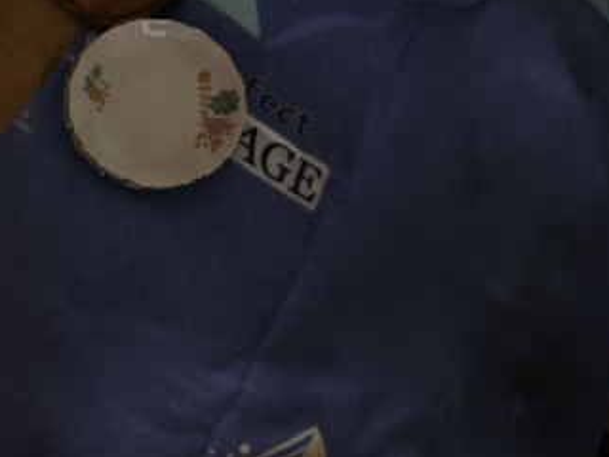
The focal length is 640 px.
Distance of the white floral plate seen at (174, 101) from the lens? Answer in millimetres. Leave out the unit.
401
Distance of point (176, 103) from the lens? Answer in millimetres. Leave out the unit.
402
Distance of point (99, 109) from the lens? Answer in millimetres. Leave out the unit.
382
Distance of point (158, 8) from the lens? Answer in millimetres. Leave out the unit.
420
